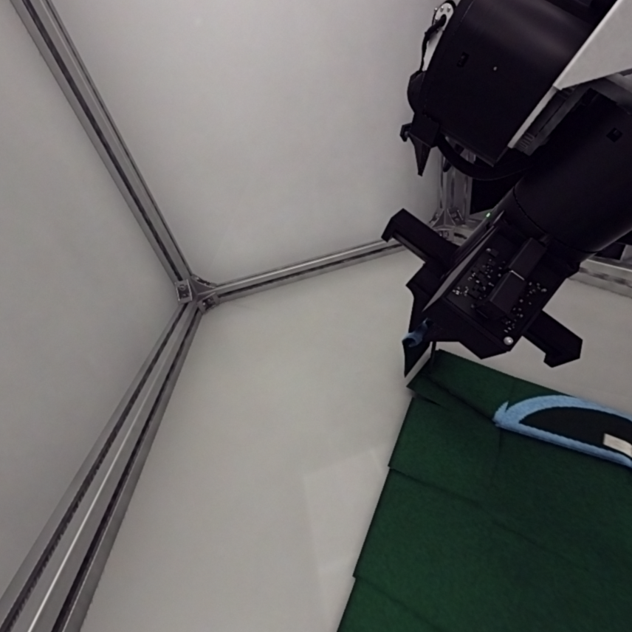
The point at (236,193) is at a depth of 62.2 cm.
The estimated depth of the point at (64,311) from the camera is 33.4 cm.
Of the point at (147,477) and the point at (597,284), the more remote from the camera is the point at (597,284).
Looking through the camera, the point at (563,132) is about 11.4 cm away.
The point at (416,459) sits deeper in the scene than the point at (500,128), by 11.1 cm.
